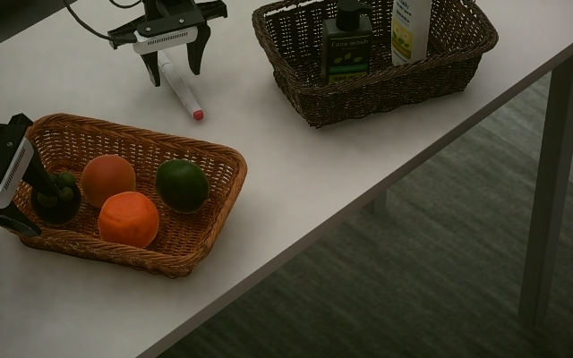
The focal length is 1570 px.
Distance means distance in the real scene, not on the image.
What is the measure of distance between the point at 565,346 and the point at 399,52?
87.8 centimetres

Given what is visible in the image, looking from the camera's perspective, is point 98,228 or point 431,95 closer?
point 98,228

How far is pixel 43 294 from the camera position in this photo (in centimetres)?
189.0

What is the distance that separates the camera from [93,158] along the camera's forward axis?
6.616ft

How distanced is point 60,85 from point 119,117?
11.0 cm

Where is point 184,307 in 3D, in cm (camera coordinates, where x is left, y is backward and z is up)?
(12.1, -187.4, -15.3)

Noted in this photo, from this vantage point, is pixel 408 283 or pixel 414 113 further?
pixel 408 283

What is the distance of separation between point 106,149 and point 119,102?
151mm

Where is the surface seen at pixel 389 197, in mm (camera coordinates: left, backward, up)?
(-203, -3083, -36)

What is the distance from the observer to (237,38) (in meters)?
2.25

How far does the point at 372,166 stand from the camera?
2.05 meters

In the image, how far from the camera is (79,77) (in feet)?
7.17

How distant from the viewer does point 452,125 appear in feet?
6.91

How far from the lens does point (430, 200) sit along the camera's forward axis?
3.08m

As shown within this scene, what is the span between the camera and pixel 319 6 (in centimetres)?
215.3

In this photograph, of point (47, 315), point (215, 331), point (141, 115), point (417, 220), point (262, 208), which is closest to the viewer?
point (47, 315)

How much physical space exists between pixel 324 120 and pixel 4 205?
0.53 metres

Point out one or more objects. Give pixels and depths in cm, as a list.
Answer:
- orange mandarin [127, 208]: 188.7 cm
- green lime [189, 187]: 191.5 cm
- white marker pen [182, 86]: 214.4 cm
